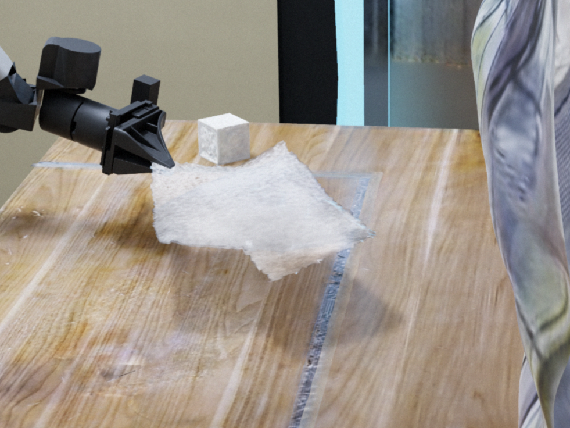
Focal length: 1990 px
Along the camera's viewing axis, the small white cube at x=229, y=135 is 2.74 meters out.
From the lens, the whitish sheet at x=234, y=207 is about 2.27 meters away.
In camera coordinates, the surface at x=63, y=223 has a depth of 2.54 meters.
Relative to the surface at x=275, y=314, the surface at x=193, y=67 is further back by 1.84 meters.
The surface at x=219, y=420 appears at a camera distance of 2.00 meters.
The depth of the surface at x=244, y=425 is 1.99 meters.
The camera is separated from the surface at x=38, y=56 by 4.12 meters.
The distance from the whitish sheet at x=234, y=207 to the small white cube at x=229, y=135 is 0.48 meters.
